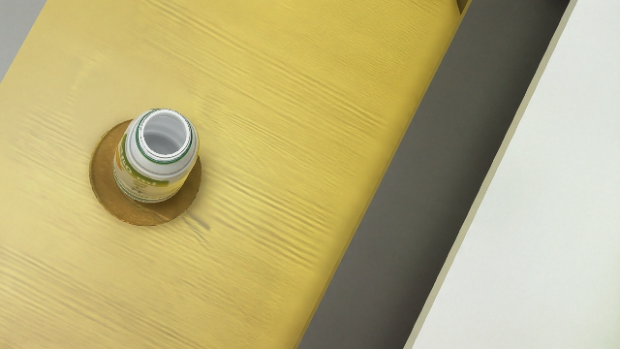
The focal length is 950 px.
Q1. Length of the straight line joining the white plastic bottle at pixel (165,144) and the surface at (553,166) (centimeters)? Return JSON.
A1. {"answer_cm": 39}

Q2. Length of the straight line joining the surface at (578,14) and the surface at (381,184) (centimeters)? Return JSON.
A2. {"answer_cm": 23}

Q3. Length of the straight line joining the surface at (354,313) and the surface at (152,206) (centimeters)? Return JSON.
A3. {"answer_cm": 22}

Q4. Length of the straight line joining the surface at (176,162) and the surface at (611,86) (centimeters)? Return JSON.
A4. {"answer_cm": 30}

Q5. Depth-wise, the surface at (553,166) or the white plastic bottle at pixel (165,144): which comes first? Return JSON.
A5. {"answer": "surface at (553,166)"}

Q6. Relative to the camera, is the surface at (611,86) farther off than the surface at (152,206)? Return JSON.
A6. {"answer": false}

